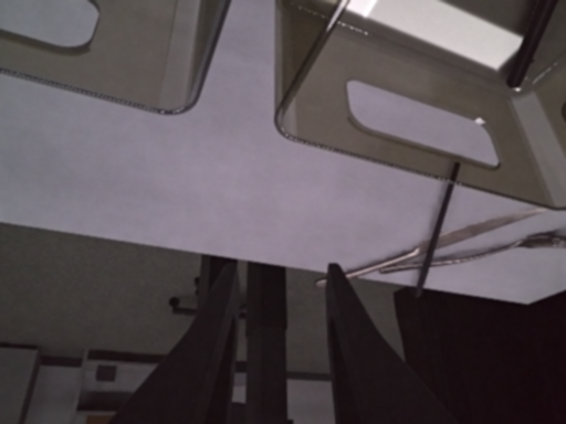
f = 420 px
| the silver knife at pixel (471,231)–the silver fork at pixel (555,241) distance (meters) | 0.084 |
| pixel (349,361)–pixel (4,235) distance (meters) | 1.950 |
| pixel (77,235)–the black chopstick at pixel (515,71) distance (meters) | 1.762 |
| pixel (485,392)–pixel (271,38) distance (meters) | 1.938 |
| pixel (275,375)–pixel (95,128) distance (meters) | 0.543 |
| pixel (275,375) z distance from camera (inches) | 26.8 |
